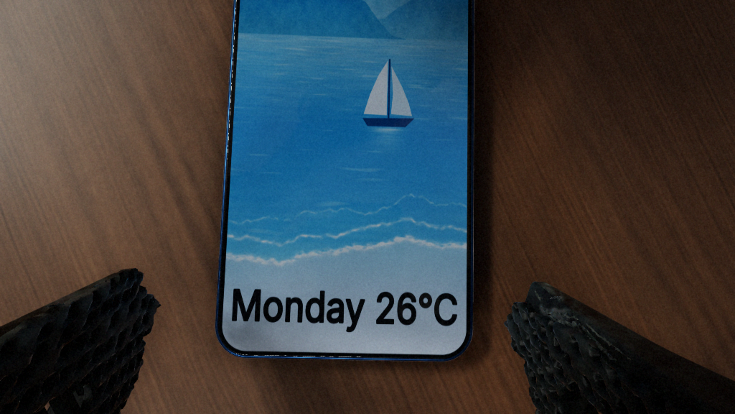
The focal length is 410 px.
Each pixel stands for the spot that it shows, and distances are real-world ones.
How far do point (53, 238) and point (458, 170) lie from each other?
12.8 cm

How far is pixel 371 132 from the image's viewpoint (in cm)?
12.8

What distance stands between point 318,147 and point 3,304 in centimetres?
10.7

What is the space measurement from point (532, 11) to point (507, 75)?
0.025 metres

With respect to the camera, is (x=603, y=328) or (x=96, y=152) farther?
(x=96, y=152)

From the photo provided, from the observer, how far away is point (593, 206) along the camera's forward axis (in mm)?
140

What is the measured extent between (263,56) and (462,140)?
0.221ft

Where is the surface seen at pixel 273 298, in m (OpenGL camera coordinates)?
(-0.028, -0.027, -0.122)

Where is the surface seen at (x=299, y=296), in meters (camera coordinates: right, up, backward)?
(-0.020, -0.027, -0.123)

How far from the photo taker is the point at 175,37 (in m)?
0.136

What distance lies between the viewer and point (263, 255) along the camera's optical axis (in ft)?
0.405

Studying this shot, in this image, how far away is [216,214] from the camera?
132mm

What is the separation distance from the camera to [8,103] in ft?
0.429

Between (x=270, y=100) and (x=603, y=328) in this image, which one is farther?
(x=270, y=100)

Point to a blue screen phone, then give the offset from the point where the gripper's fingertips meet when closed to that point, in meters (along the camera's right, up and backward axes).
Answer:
[390, 246], offset (0.015, 0.010, -0.026)

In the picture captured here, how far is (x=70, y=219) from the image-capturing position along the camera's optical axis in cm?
12.9

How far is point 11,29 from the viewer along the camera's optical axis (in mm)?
133
